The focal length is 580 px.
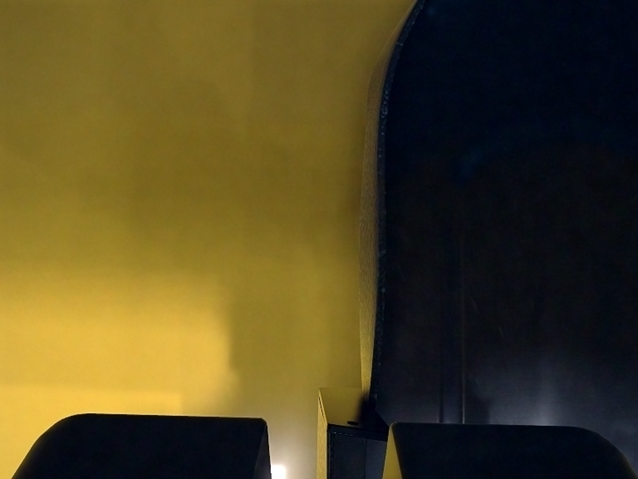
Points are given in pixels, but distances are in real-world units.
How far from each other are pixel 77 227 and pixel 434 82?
0.421 feet

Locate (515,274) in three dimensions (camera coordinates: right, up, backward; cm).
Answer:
(5.9, -1.1, -17.3)

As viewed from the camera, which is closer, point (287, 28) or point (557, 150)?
point (557, 150)

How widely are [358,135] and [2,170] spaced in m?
0.123

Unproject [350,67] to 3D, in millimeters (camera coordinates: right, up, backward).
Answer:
(11, 59, -199)

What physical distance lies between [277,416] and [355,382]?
3.0cm

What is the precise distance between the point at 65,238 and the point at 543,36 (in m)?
0.169

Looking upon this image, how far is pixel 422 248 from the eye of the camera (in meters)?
0.170

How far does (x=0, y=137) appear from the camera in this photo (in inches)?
7.81

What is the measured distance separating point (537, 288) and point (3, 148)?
18.2cm

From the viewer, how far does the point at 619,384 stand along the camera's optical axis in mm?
174

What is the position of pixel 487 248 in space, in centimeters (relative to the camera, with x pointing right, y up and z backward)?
(5.0, -0.3, -17.2)

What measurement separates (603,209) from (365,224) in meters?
0.075

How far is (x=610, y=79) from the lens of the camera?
0.574 ft

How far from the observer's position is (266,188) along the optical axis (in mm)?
200

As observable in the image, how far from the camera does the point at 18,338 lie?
7.87 inches

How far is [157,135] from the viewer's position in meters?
0.199

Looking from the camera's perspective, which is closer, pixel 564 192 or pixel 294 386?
pixel 564 192

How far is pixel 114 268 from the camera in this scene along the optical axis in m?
0.200

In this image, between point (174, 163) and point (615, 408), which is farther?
point (174, 163)

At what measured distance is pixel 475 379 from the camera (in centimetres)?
17.2
